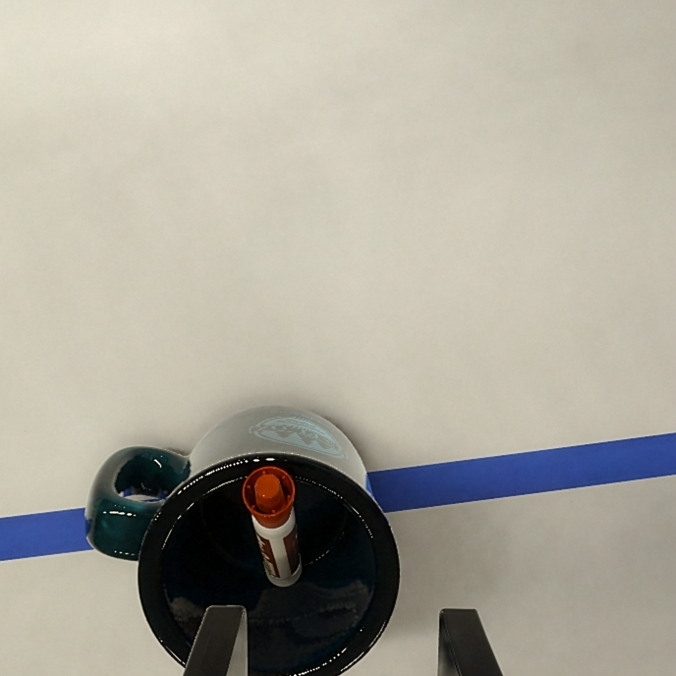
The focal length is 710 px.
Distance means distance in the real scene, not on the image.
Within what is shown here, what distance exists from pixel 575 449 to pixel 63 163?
0.962ft

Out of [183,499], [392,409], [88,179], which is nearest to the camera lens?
[183,499]

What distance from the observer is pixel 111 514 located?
280 millimetres

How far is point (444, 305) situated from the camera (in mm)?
358

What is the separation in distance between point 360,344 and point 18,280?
6.64 inches

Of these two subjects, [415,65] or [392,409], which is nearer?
[415,65]

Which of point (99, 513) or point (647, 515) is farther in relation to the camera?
point (647, 515)

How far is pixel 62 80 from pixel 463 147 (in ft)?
0.620

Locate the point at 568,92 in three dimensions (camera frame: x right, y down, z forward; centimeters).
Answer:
(11.0, -11.7, 34.4)

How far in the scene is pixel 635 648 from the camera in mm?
400

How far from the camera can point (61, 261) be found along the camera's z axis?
342 mm

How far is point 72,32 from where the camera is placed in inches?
12.80

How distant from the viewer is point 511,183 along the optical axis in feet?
1.147

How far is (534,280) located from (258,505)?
184mm

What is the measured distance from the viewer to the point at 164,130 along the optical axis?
0.335m

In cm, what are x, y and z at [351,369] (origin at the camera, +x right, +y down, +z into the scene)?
(0.7, 1.6, 36.1)

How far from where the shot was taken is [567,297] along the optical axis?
36.1cm

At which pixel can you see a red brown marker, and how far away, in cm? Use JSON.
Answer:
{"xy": [282, 568], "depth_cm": 32.2}
